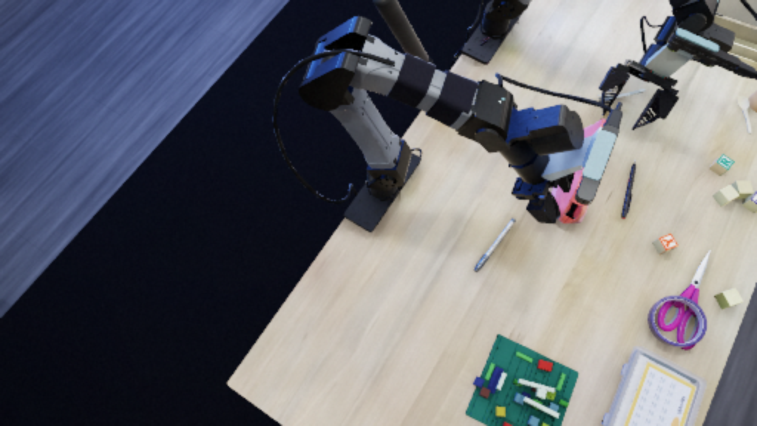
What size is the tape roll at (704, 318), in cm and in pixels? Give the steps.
Actual size ≈ 9.5 cm
Edges: (677, 295), (677, 347)
Apparent size = 347 - 295 = 52 px
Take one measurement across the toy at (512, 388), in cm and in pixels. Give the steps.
Actual size ≈ 15.7 cm
Edges: (482, 374), (564, 414)
Apparent size = sqrt((564 - 482)^2 + (414 - 374)^2) = 91 px
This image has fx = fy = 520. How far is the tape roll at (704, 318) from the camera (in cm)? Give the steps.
Distance = focal length * actual size / apparent size = 520 * 9.5 / 52 = 95.0 cm
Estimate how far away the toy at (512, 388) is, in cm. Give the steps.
Distance = focal length * actual size / apparent size = 520 * 15.7 / 91 = 89.7 cm
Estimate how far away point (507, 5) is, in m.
1.116
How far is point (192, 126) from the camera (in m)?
2.226
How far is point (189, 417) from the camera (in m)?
1.778
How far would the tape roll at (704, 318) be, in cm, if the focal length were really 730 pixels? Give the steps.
Distance = focal length * actual size / apparent size = 730 * 9.5 / 52 = 133.4 cm
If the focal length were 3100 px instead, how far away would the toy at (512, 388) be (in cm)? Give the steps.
Distance = focal length * actual size / apparent size = 3100 * 15.7 / 91 = 534.8 cm
